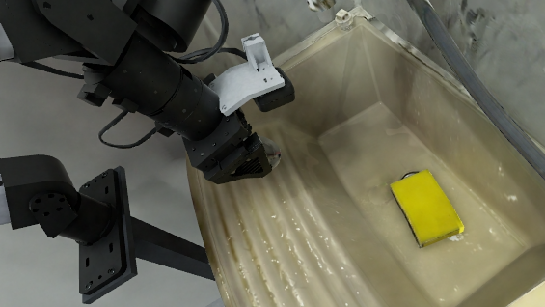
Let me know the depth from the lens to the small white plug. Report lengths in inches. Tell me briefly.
It's roughly 21.0 inches from the lens.

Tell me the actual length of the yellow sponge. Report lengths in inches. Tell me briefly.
Probably 4.7 inches.

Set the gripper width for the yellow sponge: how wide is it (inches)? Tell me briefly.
Around 3.0 inches, I'd say.

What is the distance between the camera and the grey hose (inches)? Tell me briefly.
12.3 inches.

